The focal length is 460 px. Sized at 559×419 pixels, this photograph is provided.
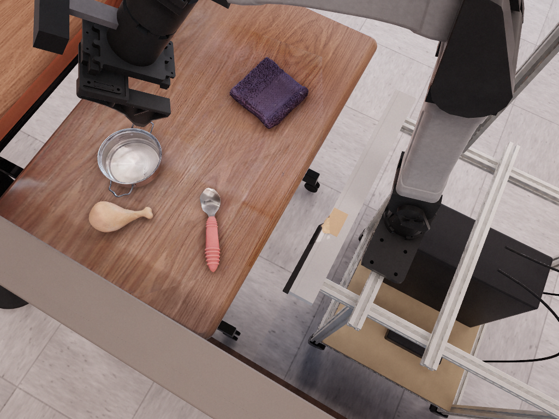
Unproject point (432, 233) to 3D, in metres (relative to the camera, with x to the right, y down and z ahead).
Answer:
(0.313, 0.050, 0.935)

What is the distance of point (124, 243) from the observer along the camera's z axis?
70.3 cm

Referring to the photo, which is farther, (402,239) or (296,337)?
(296,337)

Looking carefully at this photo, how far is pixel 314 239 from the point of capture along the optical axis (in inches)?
28.21

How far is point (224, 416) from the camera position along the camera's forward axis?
42.5cm

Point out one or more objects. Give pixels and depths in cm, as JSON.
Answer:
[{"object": "spoon", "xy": [208, 204], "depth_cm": 73.3}, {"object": "silver metal pot", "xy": [131, 167], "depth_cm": 74.8}, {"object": "light orange chicken leg", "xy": [107, 217], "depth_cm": 68.0}, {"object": "purple folded cloth", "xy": [270, 96], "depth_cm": 79.8}]

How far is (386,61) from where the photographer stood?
5.416 ft

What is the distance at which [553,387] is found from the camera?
127.9 centimetres

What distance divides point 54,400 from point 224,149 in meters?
0.88

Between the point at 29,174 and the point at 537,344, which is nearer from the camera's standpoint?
the point at 29,174

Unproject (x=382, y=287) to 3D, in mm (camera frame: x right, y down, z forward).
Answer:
(268, 204, 1192)

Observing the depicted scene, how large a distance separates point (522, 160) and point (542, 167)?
2.75 inches

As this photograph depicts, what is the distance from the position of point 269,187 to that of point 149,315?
350 mm

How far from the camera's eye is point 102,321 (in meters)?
0.45

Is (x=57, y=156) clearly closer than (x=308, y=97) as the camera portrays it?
Yes

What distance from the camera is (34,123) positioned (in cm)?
146.8

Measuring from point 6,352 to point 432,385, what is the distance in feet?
3.63

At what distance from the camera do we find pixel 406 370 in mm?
1120
